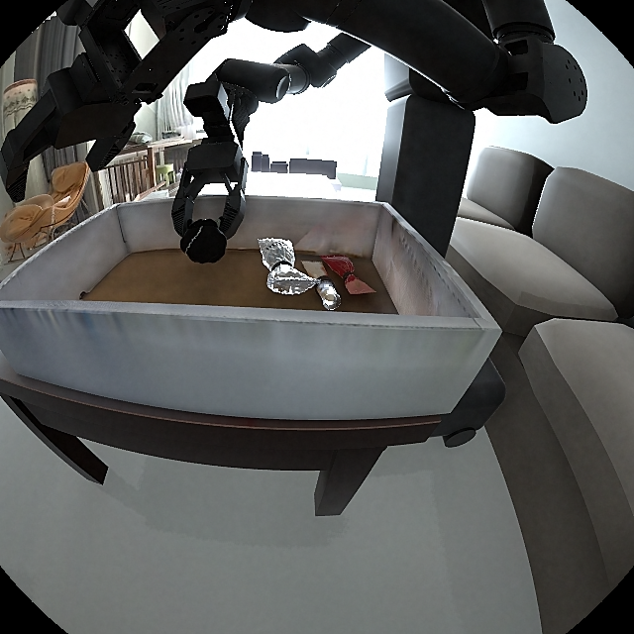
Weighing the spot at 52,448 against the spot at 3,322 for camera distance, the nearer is the spot at 3,322.
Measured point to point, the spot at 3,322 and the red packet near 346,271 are 0.43 metres apart.
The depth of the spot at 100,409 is 0.20 metres.
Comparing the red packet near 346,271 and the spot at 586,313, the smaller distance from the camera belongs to the red packet near 346,271.
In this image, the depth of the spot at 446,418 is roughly 0.61 metres.
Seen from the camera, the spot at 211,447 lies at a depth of 0.33 metres.
